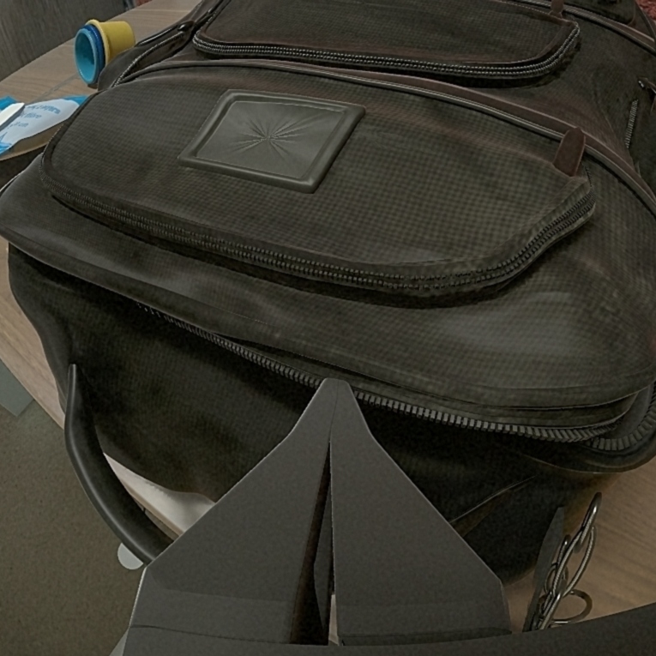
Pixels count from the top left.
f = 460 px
<question>Which of pixel (309, 229) and pixel (520, 80) is closer to the fingertips of the robot arm?</question>
<answer>Pixel (309, 229).</answer>
<question>Pixel (607, 508), left or right of the fingertips, and how much? Give it in cm.</question>
<answer>Right: 13.7 cm.</answer>
<question>How far in front of the end effector tip, along its axis, is pixel (607, 508)? Give it in cm.</question>
<answer>About 2.0 cm.</answer>
